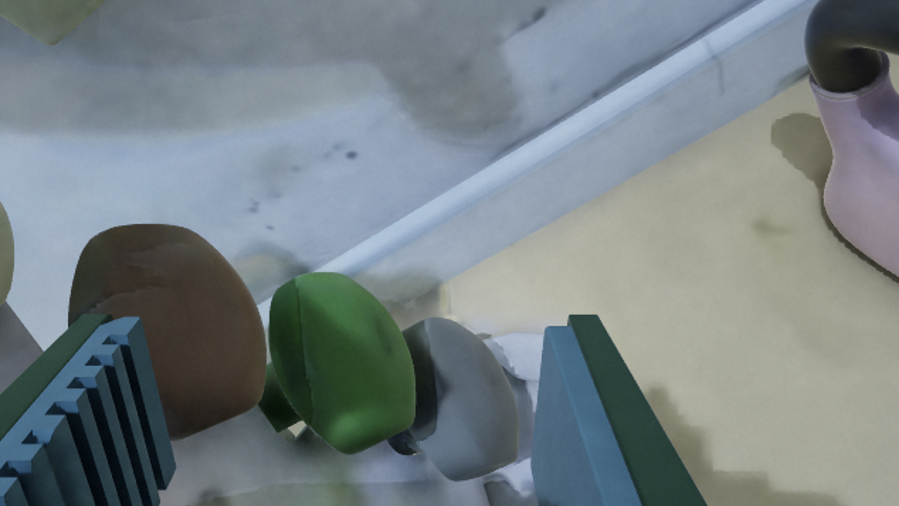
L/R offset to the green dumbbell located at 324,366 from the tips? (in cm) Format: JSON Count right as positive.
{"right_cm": -2.8}
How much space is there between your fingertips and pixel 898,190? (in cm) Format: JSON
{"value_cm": 32.3}
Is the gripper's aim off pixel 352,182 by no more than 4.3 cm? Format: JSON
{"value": false}
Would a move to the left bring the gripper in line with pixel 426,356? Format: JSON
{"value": false}
